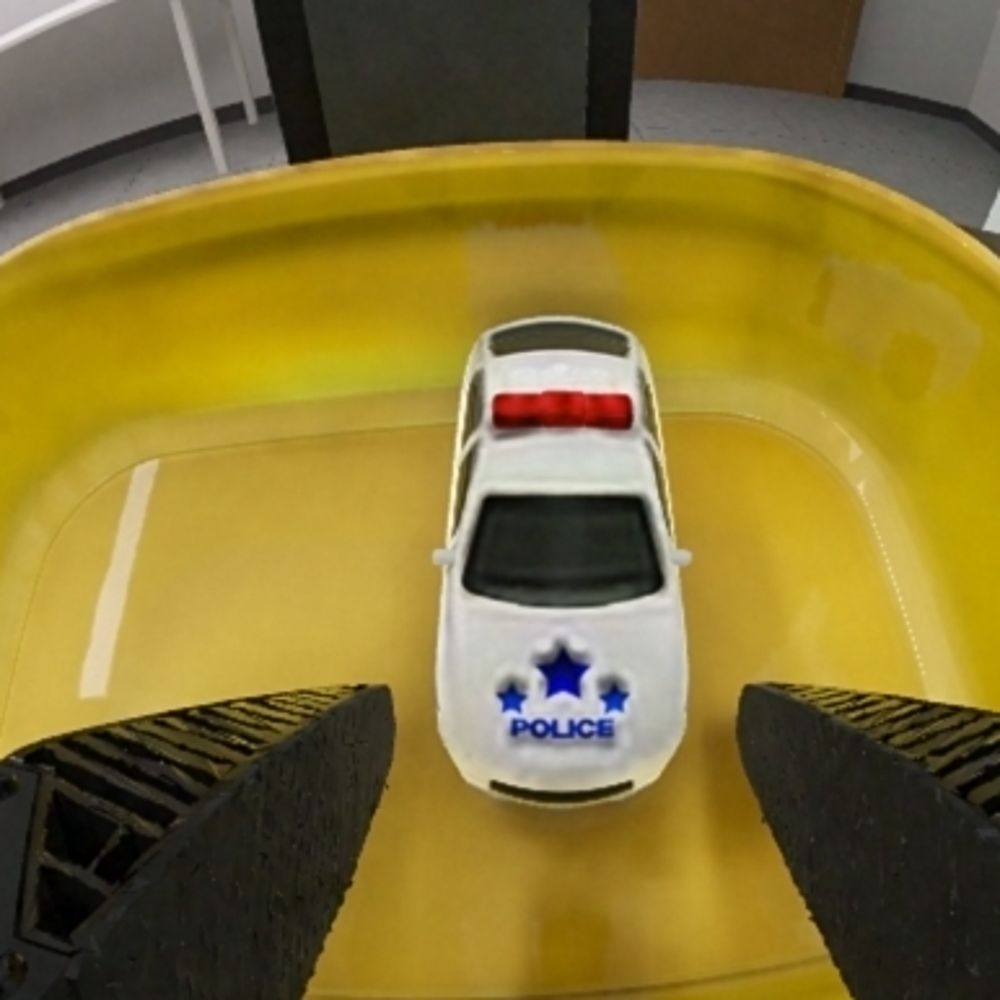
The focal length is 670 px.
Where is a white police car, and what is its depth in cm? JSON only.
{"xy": [522, 721], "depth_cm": 10.0}
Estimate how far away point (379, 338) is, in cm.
14.7
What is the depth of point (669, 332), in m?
0.151
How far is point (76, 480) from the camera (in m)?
0.149
